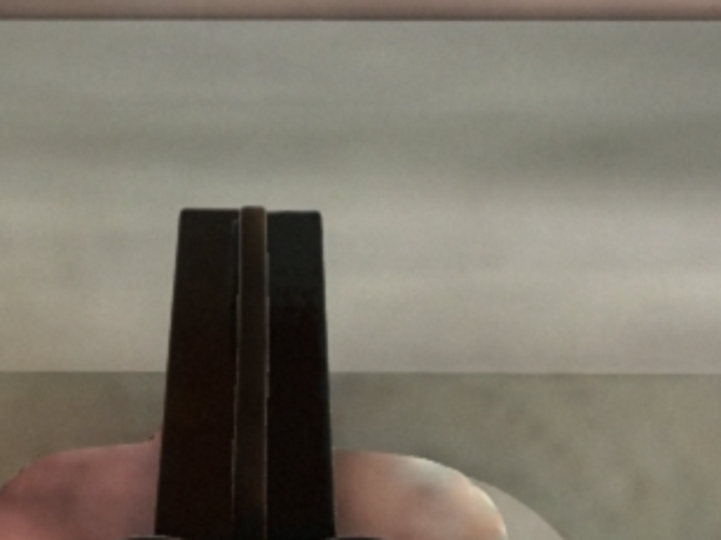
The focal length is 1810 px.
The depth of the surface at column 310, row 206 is 0.38m.
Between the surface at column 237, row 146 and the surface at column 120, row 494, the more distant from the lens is the surface at column 237, row 146.
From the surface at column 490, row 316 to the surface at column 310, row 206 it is 0.05m.
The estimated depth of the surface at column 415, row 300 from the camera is 0.39m.
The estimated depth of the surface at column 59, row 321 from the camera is 0.39m.
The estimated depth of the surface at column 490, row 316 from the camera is 0.39m.
